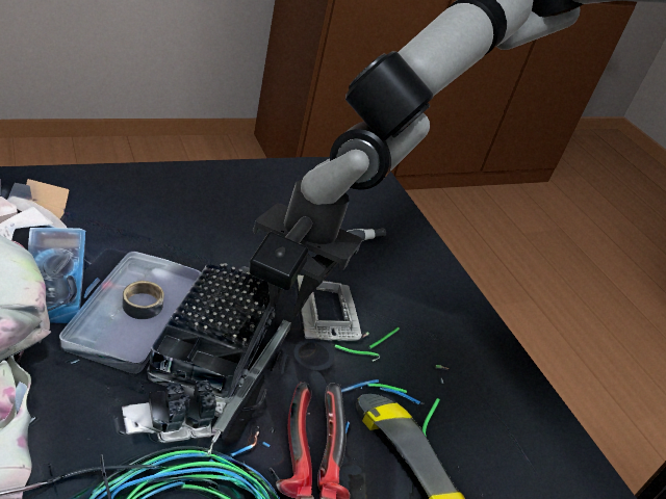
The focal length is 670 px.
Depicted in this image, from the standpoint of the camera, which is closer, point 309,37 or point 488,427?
point 488,427

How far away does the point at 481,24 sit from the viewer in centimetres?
66.6

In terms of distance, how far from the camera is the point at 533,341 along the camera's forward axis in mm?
2067

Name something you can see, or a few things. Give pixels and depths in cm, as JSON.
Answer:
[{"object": "black modules", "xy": [184, 417], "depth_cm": 63.3}, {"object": "combination pliers", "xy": [300, 448], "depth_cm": 63.6}, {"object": "long grey bar", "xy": [249, 379], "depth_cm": 69.7}, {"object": "white scrap", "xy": [27, 220], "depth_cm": 82.1}]

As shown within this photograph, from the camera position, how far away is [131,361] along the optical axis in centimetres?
69.6

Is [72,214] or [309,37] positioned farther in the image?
[309,37]

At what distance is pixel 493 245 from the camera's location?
242.2 centimetres

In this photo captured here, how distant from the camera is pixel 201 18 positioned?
2.300 m

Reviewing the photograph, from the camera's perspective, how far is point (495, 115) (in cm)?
248.5

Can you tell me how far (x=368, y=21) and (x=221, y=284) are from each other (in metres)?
1.488

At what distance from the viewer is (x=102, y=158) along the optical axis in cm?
232.7

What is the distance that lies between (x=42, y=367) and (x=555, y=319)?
1812mm

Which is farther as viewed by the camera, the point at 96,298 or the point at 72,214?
the point at 72,214

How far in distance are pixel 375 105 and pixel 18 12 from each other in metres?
1.890

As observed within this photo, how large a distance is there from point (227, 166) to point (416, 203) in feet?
5.215

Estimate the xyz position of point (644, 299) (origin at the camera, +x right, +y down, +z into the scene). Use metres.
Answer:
(1.097, 0.178, 2.361)

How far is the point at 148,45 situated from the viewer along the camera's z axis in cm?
229.3

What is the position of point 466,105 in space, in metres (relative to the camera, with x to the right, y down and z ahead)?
(0.478, -0.515, 2.398)
